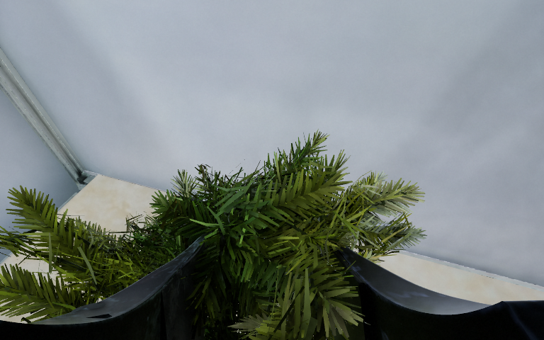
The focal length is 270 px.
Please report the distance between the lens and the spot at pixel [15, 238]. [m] 0.132
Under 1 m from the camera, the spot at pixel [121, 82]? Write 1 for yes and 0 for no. 1
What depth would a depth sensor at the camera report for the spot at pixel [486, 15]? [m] 0.242
